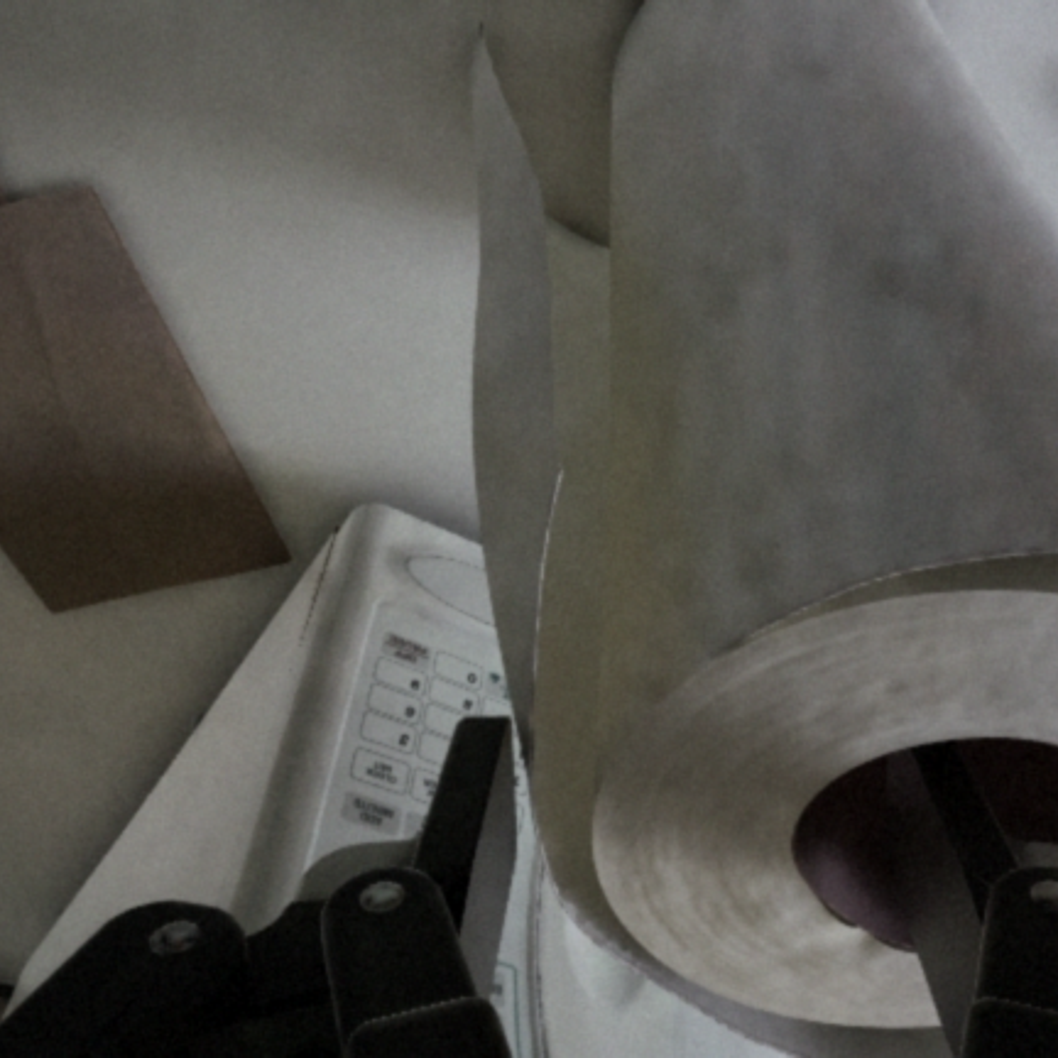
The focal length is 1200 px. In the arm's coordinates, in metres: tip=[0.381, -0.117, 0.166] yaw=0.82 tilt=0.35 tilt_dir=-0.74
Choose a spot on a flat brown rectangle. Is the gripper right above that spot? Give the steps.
Flat brown rectangle: pixel (77, 439)
Where the gripper would land: (662, 109)
Offset right in the picture ~ -0.214 m
Offset up in the picture ~ -0.120 m
Picture right, in the arm's axes = (cos(yaw), sin(yaw)) = (cos(0.82), sin(0.82)) = (0.682, 0.731)
Picture up, in the arm's axes = (-sin(yaw), cos(yaw)) = (-0.731, 0.682)
Move = offset right * picture right + offset up * picture up = -0.214 * (0.682, 0.731) + (-0.120) * (-0.731, 0.682) = (-0.058, -0.238) m
Goal = tip + move = (0.381, -0.117) + (-0.058, -0.238) = (0.323, -0.355) m
Length of the move = sqrt((-0.058)**2 + (-0.238)**2) = 0.245 m
Lined up (within 0.02 m)? 0.245 >= 0.02, so no
